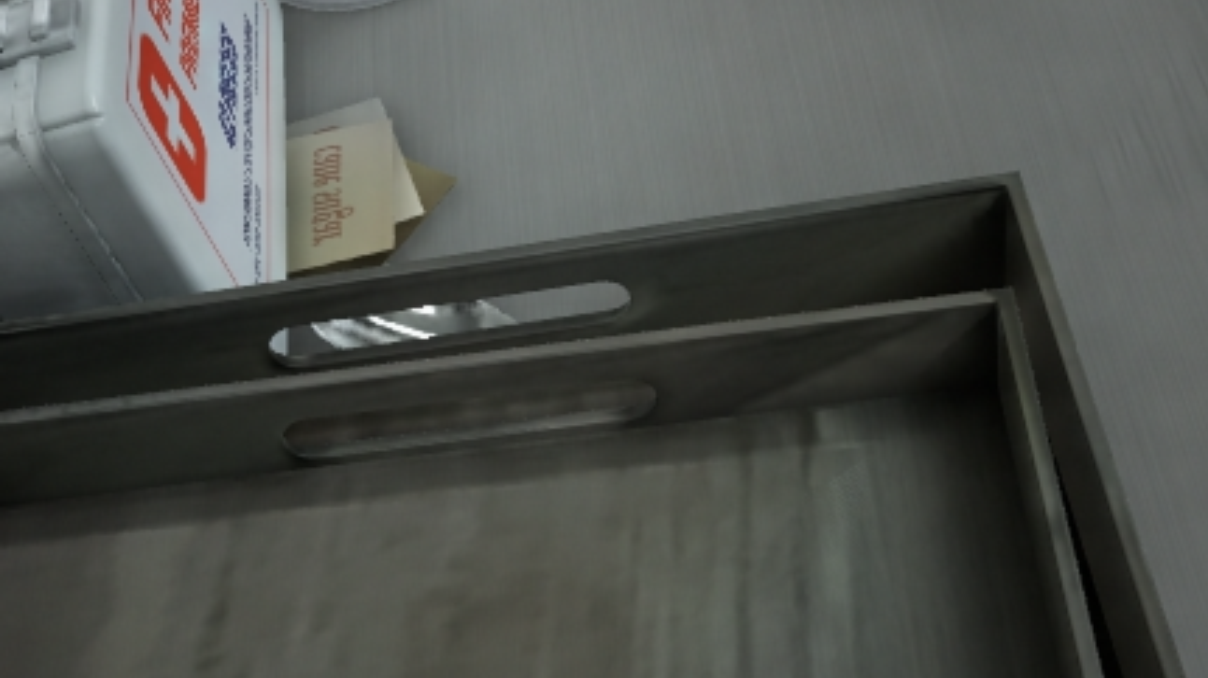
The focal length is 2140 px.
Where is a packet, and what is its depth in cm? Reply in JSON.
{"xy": [351, 219], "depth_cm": 66.4}
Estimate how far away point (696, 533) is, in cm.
51.8
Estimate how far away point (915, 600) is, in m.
0.500
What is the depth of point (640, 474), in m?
0.532
